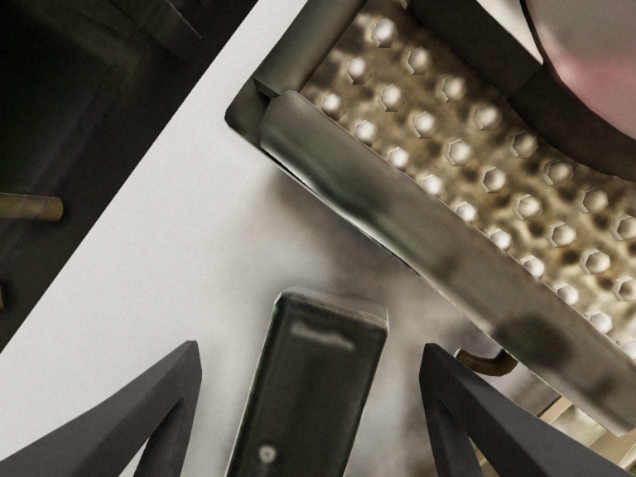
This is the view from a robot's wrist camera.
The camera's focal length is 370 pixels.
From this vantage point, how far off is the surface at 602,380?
The camera is 67 millimeters from the surface at 602,380.

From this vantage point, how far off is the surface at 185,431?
The camera is 94 millimeters from the surface at 185,431.

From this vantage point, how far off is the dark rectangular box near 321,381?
The camera is 111 millimeters from the dark rectangular box near 321,381.

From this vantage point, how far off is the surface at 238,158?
The camera is 127 millimeters from the surface at 238,158.

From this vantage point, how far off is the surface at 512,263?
The camera is 66 millimeters from the surface at 512,263.

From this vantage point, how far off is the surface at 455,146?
The camera is 66 millimeters from the surface at 455,146.

